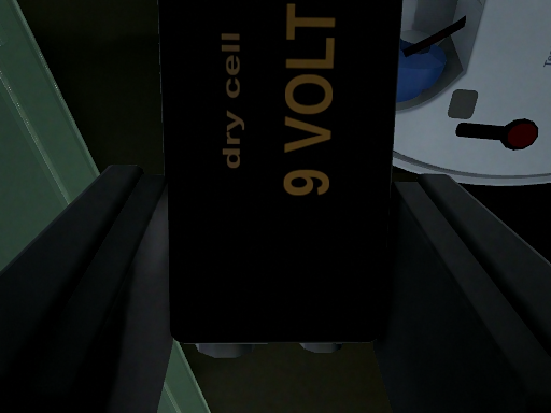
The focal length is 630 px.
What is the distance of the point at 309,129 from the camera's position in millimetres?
68

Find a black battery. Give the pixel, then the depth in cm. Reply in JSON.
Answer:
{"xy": [319, 93], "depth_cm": 6.7}

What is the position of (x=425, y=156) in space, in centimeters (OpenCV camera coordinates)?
(2.8, -0.9, 12.0)

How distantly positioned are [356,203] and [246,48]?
0.021 m

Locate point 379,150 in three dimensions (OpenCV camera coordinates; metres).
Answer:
(0.011, -0.006, 0.069)

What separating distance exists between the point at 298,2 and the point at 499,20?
5.2 cm

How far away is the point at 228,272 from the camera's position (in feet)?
0.237

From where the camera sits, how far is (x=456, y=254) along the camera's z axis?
0.175ft

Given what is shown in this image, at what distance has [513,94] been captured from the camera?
111 mm

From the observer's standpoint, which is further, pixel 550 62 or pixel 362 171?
pixel 550 62

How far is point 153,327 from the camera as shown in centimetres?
6.2

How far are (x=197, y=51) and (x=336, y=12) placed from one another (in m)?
0.015

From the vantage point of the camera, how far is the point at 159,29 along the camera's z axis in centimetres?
6.6

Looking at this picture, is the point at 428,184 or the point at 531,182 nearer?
the point at 428,184

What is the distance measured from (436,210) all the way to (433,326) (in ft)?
0.046

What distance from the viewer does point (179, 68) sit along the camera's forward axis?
0.216 ft

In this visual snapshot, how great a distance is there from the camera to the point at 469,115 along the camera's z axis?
114mm
